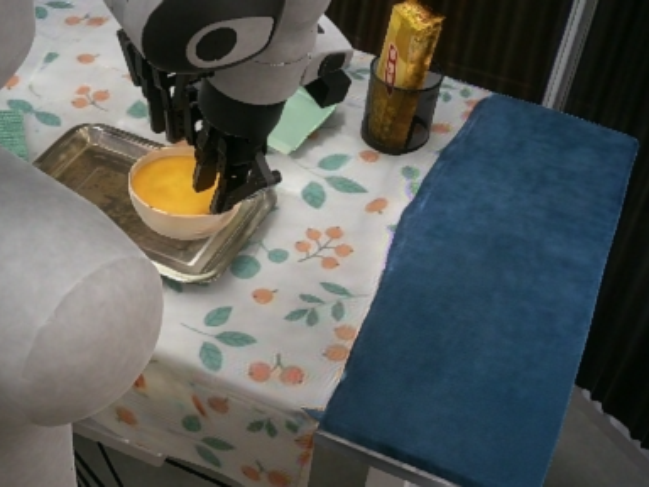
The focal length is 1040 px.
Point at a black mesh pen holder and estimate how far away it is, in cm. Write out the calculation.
Position in the image: (392, 109)
Edges: (366, 100), (434, 110)
Apparent size = √((434 - 366)² + (110 - 100)²) = 69 px
Real size ≈ 7.6 cm
Depth = focal length · real size / apparent size = 1040 · 7.6 / 69 = 114.6 cm
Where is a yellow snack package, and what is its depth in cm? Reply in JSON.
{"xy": [408, 22], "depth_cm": 110.3}
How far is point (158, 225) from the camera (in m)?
1.016
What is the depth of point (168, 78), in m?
1.010
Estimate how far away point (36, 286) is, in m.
0.453
